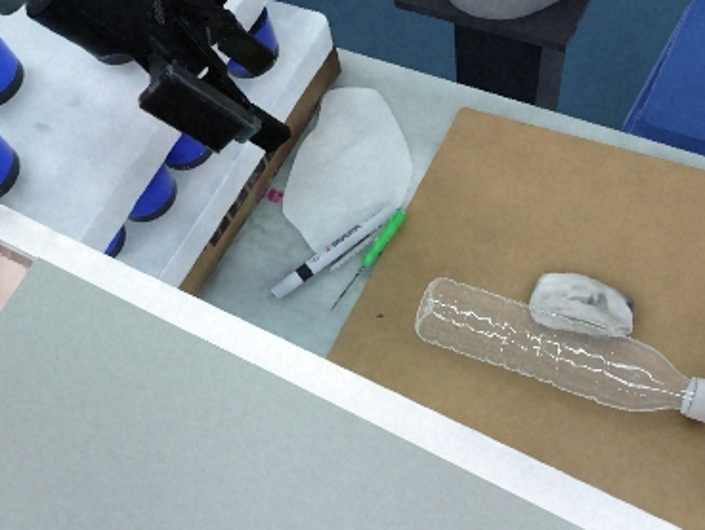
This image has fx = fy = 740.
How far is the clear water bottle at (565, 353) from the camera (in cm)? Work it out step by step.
Actual span ≈ 22.0 cm
Edge pixels: (420, 305), (693, 396)
Apparent span = √((693 - 420)² + (396 - 305)²) = 288 px
Depth = focal length × actual span / apparent span = 740 × 22.0 / 288 = 56.5 cm
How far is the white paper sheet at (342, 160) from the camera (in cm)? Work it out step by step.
Actual span ≈ 13.9 cm
Edge pixels: (284, 193), (401, 128)
Apparent span = √((401 - 284)² + (193 - 128)²) = 134 px
Depth = focal length × actual span / apparent span = 740 × 13.9 / 134 = 76.8 cm
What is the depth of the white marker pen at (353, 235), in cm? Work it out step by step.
Actual span ≈ 11.4 cm
Edge pixels: (300, 275), (393, 206)
Apparent span = √((393 - 300)² + (275 - 206)²) = 116 px
Depth = focal length × actual span / apparent span = 740 × 11.4 / 116 = 72.7 cm
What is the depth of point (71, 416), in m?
0.222
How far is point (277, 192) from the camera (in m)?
0.778
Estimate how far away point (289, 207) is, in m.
0.761
